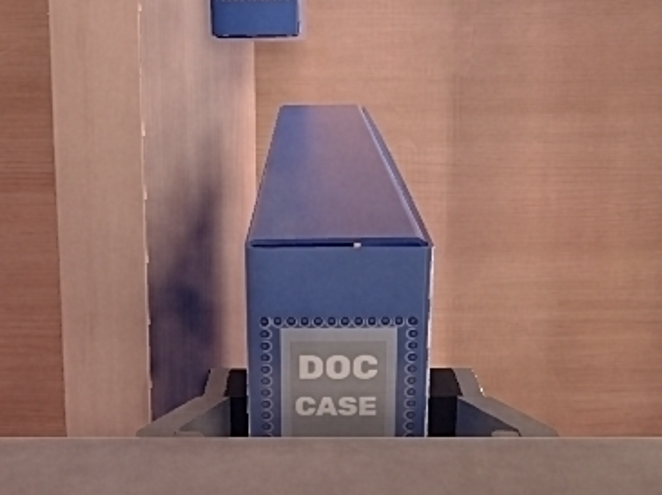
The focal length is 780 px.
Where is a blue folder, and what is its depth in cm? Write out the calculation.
Position in the image: (321, 320)
Edge pixels: (245, 270), (433, 270)
Apparent size = 433 − 245 = 188 px
True size ≈ 3.8 cm
Distance = focal length × true size ÷ apparent size = 780 × 3.8 ÷ 188 = 15.8 cm
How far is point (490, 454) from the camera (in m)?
0.138
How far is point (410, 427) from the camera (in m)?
0.164
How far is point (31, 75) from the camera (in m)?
0.574
